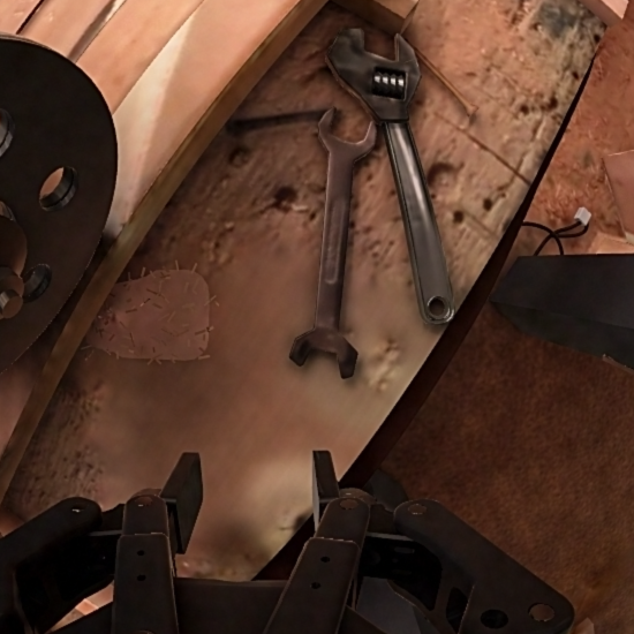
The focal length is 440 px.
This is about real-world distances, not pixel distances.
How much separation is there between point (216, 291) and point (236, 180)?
69 mm

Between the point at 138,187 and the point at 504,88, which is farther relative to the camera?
the point at 504,88

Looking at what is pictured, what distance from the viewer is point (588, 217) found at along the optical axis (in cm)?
94.5

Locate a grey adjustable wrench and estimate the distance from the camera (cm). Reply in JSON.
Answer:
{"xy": [354, 72], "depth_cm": 24.1}

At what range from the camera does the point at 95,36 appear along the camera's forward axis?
0.603ft

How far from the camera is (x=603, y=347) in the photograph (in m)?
0.64

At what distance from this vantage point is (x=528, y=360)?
1.01 metres

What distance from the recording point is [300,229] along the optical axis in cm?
26.2

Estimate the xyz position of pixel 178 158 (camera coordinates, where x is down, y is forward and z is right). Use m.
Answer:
(-0.080, 0.202, -0.069)

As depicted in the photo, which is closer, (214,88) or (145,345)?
(214,88)

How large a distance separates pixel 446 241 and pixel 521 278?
2.359 ft

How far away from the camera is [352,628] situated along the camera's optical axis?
70 millimetres

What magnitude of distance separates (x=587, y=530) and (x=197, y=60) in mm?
1538

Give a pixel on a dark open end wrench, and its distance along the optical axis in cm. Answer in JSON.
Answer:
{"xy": [351, 153], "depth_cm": 25.1}

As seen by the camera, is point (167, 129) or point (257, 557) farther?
point (257, 557)

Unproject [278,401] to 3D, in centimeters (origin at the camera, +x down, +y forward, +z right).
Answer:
(5.3, 27.2, -2.4)

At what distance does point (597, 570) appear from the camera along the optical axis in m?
1.14

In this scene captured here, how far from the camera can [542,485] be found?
3.509ft

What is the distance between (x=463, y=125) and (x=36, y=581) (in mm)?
313
